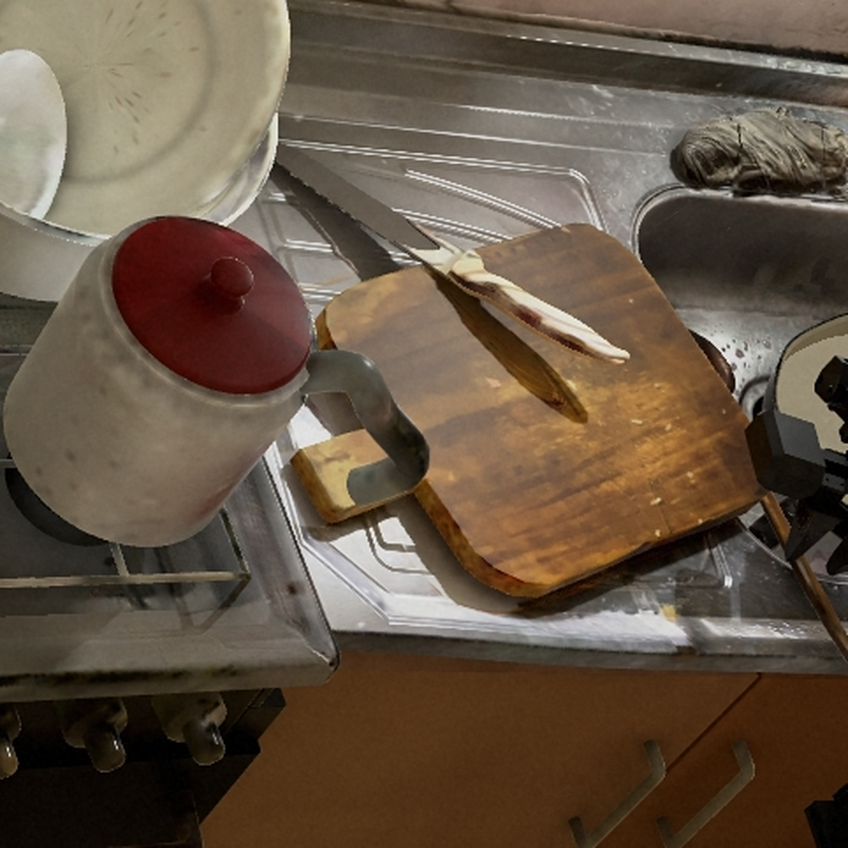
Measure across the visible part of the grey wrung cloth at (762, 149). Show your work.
Actual span ≈ 6.1 cm
Endpoints: (761, 187), (764, 109)
Span in pixels = sqrt((764 - 761)^2 + (187 - 109)^2) = 78 px
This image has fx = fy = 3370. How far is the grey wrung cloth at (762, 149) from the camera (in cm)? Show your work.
Depth = focal length * actual span / span in pixels = 3370 * 6.1 / 78 = 263.6 cm
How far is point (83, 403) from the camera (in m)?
1.968
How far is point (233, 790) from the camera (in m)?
2.319
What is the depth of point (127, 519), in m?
2.012
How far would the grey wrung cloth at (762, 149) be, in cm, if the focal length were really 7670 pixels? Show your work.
Depth = focal length * actual span / span in pixels = 7670 * 6.1 / 78 = 599.8 cm
